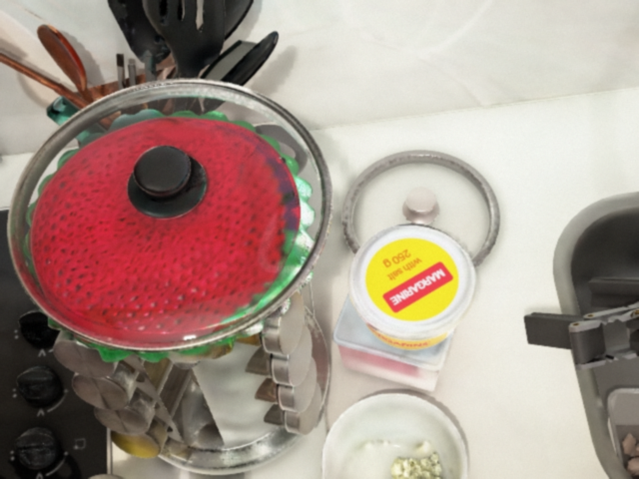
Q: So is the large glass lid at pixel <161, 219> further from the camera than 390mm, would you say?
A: Yes
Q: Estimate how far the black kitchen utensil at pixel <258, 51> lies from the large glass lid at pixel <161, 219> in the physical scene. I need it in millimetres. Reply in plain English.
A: Looks like 207mm.
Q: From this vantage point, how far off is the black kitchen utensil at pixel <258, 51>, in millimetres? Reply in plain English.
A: I'd estimate 899mm.
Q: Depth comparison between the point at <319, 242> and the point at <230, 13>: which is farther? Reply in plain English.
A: I'd go with the point at <230, 13>.
